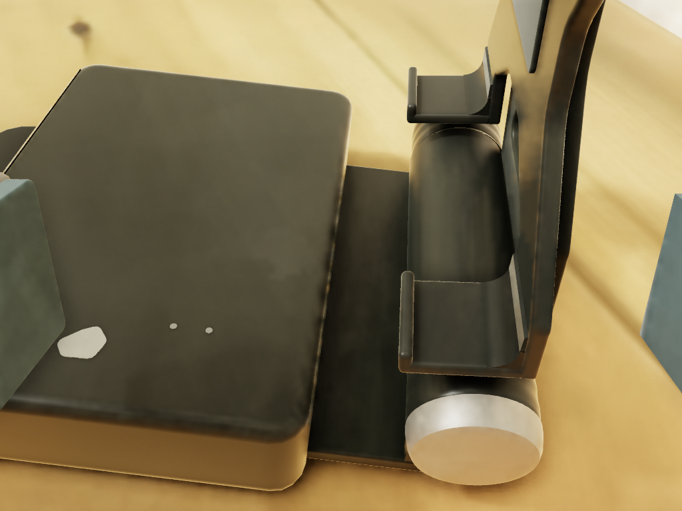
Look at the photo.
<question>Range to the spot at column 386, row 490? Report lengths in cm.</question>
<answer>11.0 cm.</answer>
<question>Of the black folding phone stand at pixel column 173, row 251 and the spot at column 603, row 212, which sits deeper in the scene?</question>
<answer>The spot at column 603, row 212.</answer>
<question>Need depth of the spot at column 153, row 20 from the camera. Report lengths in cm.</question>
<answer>21.9 cm.</answer>
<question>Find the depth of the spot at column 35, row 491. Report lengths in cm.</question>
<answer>10.6 cm.</answer>
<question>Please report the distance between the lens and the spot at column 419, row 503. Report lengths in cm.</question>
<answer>10.9 cm.</answer>
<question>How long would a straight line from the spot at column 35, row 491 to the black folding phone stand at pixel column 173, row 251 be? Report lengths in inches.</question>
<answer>1.8 in.</answer>
